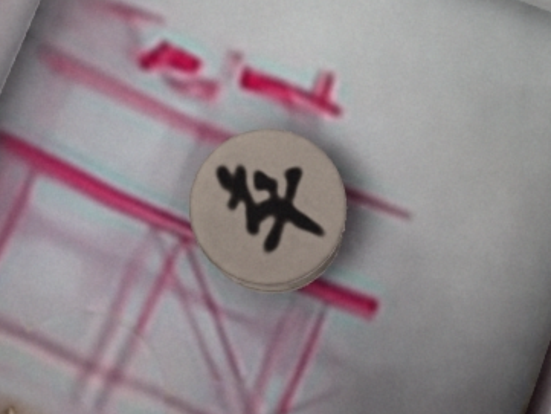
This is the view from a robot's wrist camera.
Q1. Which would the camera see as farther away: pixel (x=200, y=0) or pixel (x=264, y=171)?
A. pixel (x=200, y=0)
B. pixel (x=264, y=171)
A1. A

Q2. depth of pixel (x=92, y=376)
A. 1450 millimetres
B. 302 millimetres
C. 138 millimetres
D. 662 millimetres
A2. C

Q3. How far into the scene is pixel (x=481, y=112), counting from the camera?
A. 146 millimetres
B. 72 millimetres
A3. A

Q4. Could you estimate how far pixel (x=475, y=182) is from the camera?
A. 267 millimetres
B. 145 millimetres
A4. B

